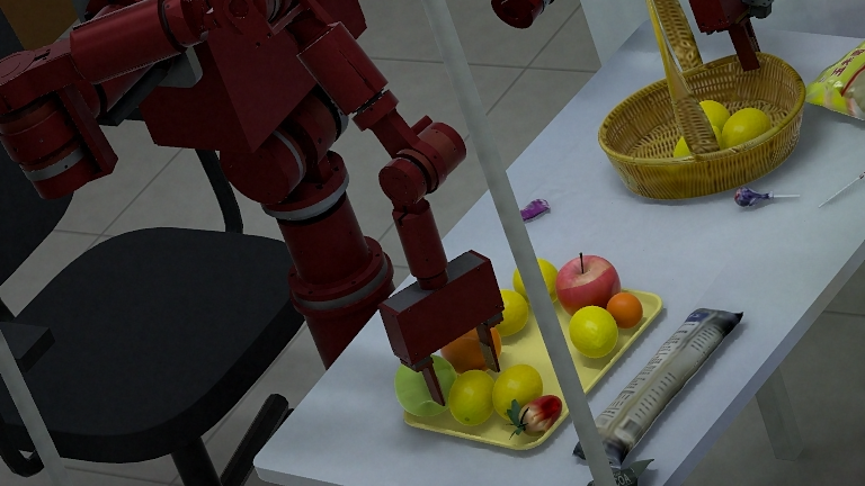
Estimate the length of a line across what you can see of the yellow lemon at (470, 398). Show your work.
Actual size ≈ 6.9 cm
Edges: (470, 425), (472, 370)
Size in pixels = sqrt((472 - 470)^2 + (425 - 370)^2) = 55 px
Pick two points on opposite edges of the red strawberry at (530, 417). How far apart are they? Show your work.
Actual size ≈ 6.0 cm
Edges: (511, 420), (560, 413)
Size in pixels = sqrt((560 - 511)^2 + (420 - 413)^2) = 49 px
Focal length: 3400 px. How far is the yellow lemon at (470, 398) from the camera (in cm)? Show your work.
Depth = focal length * actual size / size in pixels = 3400 * 6.9 / 55 = 426.5 cm
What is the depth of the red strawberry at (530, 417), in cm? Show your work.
Depth = focal length * actual size / size in pixels = 3400 * 6.0 / 49 = 416.3 cm
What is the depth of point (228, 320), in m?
5.011
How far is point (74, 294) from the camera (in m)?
5.203
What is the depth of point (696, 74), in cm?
454.4
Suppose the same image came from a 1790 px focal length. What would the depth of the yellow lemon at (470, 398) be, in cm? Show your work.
Depth = focal length * actual size / size in pixels = 1790 * 6.9 / 55 = 224.6 cm
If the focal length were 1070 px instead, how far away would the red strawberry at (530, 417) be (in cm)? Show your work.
Depth = focal length * actual size / size in pixels = 1070 * 6.0 / 49 = 131.0 cm
